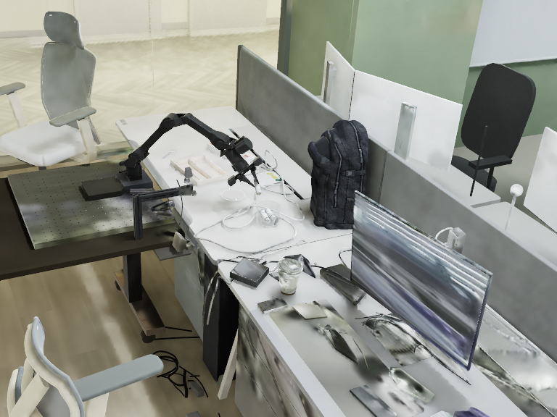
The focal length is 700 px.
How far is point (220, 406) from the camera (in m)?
3.128
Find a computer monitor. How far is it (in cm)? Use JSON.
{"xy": [391, 252], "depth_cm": 240.5}
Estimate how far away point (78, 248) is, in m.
2.854
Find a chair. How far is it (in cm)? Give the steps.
Position in the image: (38, 149)
Edge pixels: (50, 11), (50, 164)
Size in pixels = 164 − 11 = 153 px
True size ≈ 96.5 cm
Depth = focal length × true size / size in pixels = 700 × 96.5 / 153 = 441.5 cm
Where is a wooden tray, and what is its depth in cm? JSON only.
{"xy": [204, 165], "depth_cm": 361.8}
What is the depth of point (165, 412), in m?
3.078
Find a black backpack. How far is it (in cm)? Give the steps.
Position in the image: (335, 194)
Edge pixels: (337, 121), (337, 229)
Size in pixels = 229 − 121 = 108 px
True size ≈ 48.4 cm
Depth = focal length × true size / size in pixels = 700 × 48.4 / 108 = 313.7 cm
